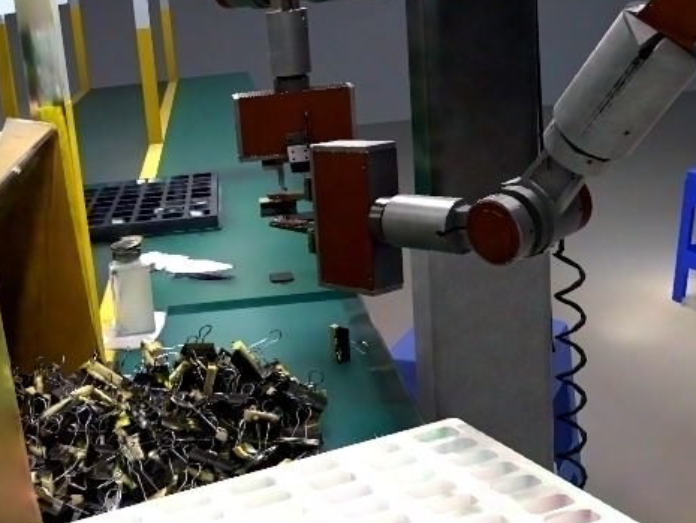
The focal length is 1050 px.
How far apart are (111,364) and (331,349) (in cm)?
27.4

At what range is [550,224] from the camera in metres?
0.970

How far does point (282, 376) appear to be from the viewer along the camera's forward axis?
118.2 cm

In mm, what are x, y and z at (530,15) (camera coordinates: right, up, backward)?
(198, 271, -1203)

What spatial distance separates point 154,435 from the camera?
1.007m

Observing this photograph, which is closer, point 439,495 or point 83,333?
point 439,495

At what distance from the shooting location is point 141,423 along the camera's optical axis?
102.9cm

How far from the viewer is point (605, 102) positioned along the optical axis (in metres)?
0.860

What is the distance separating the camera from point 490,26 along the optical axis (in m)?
1.199

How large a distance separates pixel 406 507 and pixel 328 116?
0.637 m

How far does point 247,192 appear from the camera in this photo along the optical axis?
2.324m

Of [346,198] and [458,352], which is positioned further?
[458,352]

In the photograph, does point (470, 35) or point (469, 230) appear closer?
point (469, 230)

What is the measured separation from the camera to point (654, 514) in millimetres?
2385

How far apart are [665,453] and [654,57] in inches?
79.06

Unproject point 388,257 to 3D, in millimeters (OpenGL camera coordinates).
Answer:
(39, 4, -1083)

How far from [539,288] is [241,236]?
787 millimetres
